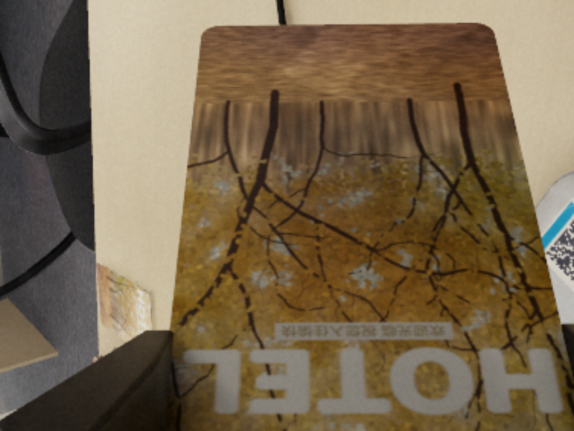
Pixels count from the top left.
- extra depth of the spot at pixel [157, 279] over the card at pixel [305, 239] (cm): 41.9
- d(the spot at pixel [197, 277], the card at pixel [305, 239]) (cm): 1.7
- distance from camera to the spot at pixel [224, 181] (cm): 12.3
- the spot at pixel [87, 171] vs the spot at pixel [477, 104] nearer: spot at pixel [477, 104]
